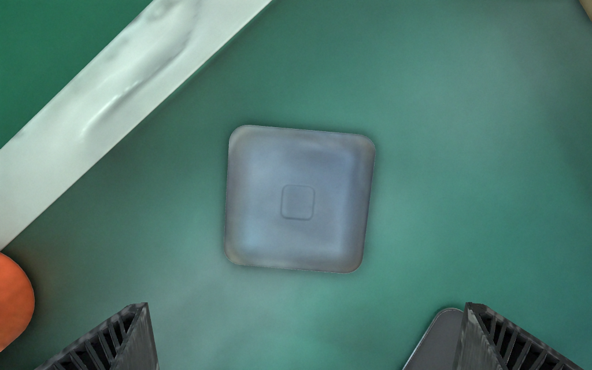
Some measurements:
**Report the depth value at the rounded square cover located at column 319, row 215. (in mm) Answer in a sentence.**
The distance from the camera to the rounded square cover located at column 319, row 215 is 220 mm.

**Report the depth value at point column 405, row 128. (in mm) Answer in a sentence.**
The distance from the camera to point column 405, row 128 is 214 mm.

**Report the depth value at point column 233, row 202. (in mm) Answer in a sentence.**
The distance from the camera to point column 233, row 202 is 220 mm.

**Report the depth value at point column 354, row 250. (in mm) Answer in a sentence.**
The distance from the camera to point column 354, row 250 is 224 mm.

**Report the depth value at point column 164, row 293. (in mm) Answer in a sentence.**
The distance from the camera to point column 164, row 293 is 235 mm.

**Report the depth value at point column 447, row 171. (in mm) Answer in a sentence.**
The distance from the camera to point column 447, row 171 is 218 mm.

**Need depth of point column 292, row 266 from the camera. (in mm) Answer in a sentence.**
Looking through the camera, point column 292, row 266 is about 226 mm away.

